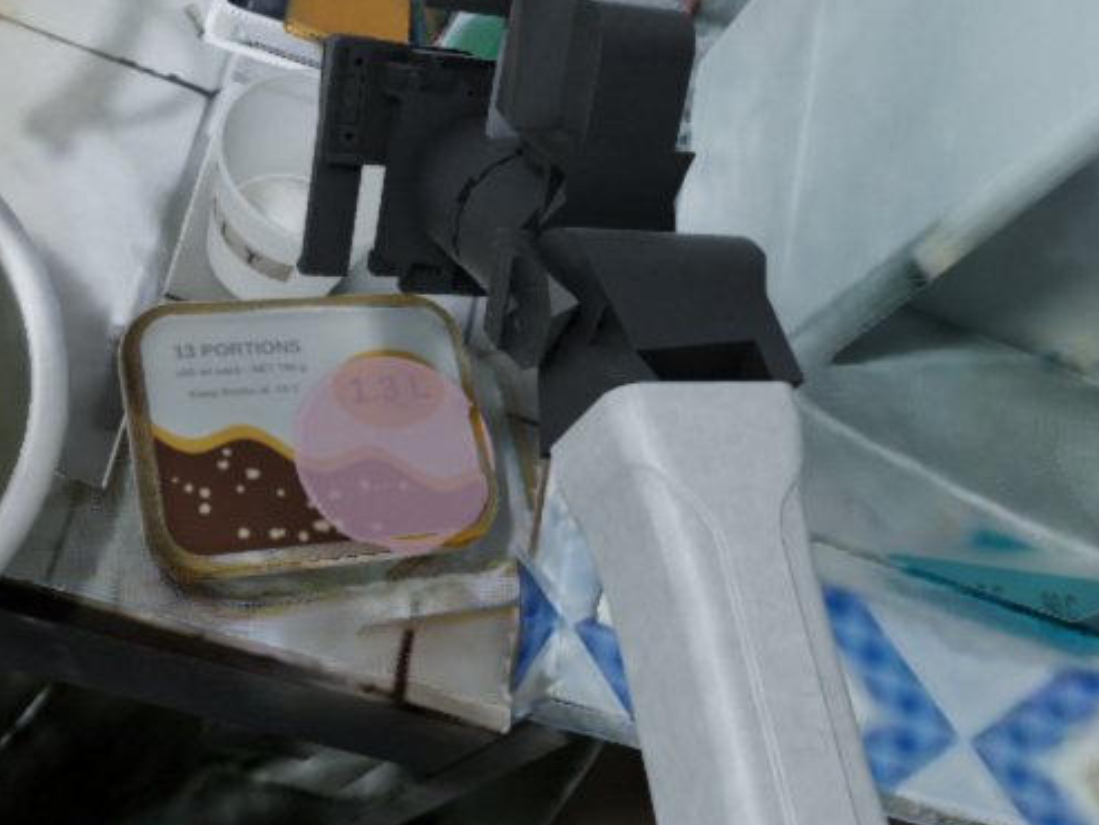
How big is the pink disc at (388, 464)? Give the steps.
Real size ≈ 11.9 cm
Edge pixels: (368, 357), (406, 555)
Size in pixels = √((406 − 368)² + (555 − 357)²) = 202 px
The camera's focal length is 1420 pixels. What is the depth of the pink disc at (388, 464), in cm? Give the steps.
Depth = focal length × real size / size in pixels = 1420 × 11.9 / 202 = 83.7 cm
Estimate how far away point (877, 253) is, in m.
0.63
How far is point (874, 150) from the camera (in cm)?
66.7
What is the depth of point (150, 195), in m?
0.96
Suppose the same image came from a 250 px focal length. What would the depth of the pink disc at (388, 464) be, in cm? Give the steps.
Depth = focal length × real size / size in pixels = 250 × 11.9 / 202 = 14.7 cm
